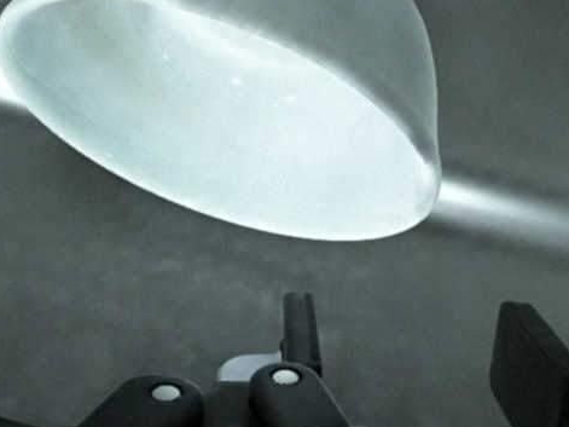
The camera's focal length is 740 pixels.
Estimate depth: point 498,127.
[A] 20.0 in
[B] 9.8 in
B
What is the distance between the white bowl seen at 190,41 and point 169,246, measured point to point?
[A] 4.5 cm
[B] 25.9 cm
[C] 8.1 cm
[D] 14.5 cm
C
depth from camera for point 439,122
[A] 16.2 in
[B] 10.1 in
B
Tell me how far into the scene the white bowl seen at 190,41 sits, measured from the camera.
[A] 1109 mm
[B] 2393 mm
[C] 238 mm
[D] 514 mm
C
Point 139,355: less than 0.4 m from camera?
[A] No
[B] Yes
B
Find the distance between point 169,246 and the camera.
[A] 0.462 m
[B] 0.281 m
B
